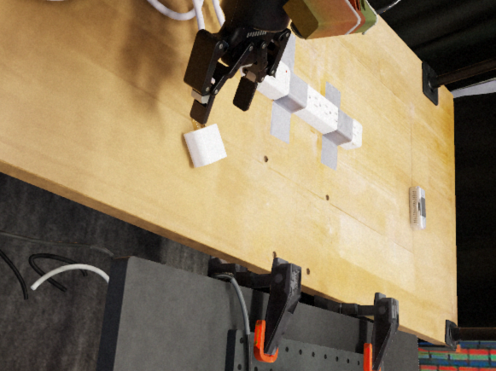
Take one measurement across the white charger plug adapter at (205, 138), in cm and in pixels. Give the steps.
True size ≈ 4.3 cm
Edges: (187, 145), (220, 134)
Apparent size = √((220 - 187)² + (145 - 134)²) = 35 px
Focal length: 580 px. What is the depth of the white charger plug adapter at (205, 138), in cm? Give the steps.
Distance from the camera = focal length × true size / apparent size = 580 × 4.3 / 35 = 71.3 cm
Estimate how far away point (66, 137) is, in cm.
57.1
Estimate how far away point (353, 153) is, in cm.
100.3
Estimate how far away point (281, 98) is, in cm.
84.0
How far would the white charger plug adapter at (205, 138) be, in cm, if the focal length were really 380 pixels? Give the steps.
Distance from the camera = focal length × true size / apparent size = 380 × 4.3 / 35 = 46.7 cm
